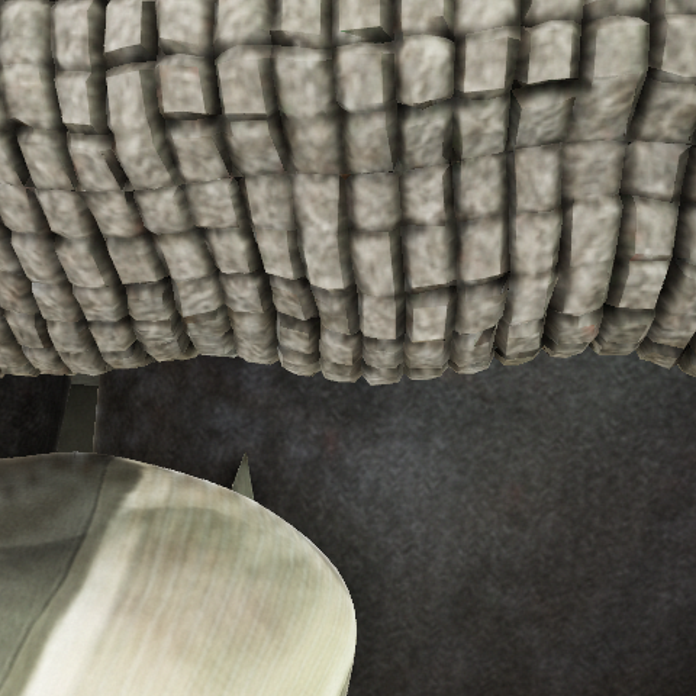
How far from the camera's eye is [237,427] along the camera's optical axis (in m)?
0.370

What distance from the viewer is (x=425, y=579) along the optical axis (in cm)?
35.3

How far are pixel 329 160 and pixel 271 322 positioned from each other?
42 mm

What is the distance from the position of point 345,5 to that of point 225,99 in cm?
2.5

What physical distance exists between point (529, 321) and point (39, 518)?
173mm

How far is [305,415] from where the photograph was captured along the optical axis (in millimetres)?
362

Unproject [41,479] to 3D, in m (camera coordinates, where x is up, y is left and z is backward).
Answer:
(-0.043, 0.099, -0.290)

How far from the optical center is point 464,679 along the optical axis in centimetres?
35.3

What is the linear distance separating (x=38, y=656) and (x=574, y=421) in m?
0.210

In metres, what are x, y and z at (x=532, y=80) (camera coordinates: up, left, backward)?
(0.043, -0.030, -0.143)

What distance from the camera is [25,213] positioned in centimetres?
16.9

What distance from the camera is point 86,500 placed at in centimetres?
28.2

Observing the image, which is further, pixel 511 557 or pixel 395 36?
pixel 511 557

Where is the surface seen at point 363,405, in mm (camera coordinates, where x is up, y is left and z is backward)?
(-23, -6, -357)

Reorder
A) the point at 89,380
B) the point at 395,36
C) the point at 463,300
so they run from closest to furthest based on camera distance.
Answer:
the point at 395,36, the point at 463,300, the point at 89,380

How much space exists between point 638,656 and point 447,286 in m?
0.242

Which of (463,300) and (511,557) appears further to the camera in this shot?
(511,557)

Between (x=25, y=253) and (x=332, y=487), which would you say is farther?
(x=332, y=487)

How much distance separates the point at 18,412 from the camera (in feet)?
1.331

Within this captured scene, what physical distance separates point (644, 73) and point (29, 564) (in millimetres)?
205

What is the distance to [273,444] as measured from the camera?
0.365 m

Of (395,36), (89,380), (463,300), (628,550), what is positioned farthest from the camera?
(89,380)

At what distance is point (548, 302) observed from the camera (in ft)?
0.541
